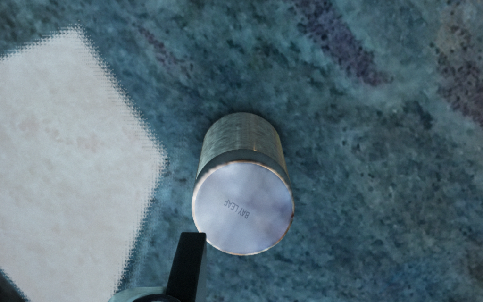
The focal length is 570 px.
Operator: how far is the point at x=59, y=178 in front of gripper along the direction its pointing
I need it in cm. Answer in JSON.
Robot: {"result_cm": 16.6}
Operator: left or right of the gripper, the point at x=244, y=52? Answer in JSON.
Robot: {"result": "left"}
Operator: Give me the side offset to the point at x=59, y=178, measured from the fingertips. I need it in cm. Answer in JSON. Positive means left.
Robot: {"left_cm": 13.8}
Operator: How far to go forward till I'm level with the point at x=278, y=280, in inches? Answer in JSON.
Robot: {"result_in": 6.7}
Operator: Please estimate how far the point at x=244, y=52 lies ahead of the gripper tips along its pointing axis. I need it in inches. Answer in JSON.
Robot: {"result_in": 6.4}
